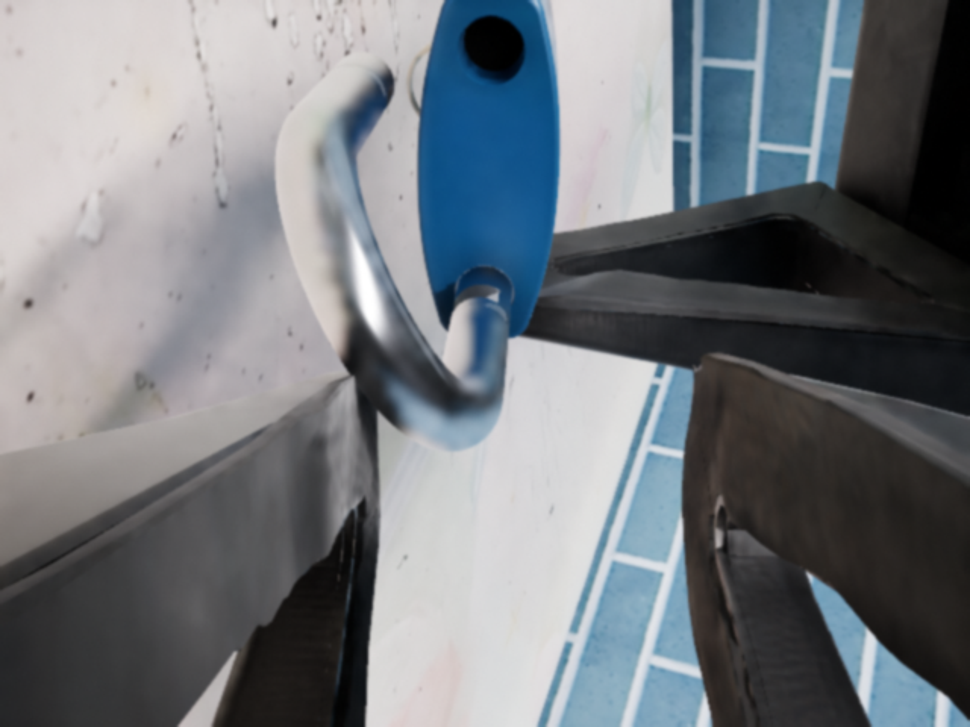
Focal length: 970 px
- aligned with the blue padlock located at <475, 129> within 0.05 meters?
- yes
- aim check on point <31, 126>, tolerance 0.04 meters
- no
- Where do I need to move, side to side and up and down, to be pointing at point <176, 23>? I need it in meters. Use a full sentence.
- Pointing the fingers straight at point <176, 23> calls for a shift of 0.061 meters to the left and 0.023 meters up.
- Along the gripper's pointing direction, how far is the fingertip plane from the blue padlock located at <475, 129>? I need it in meters. Use a full sentence.
- Moving straight along its axis, the tool tip reaches the level of the blue padlock located at <475, 129> after 0.025 meters.
- Relative to my gripper, is point <402, 220> on the left or the right? Use a full sentence.
- Measured against the claw, point <402, 220> lies left.
- In the approach direction, what's the distance between the fingertips and point <31, 126>? I need it in meters. Use a full sentence.
- The approach depth from the fingertips to point <31, 126> is about 0.080 meters.
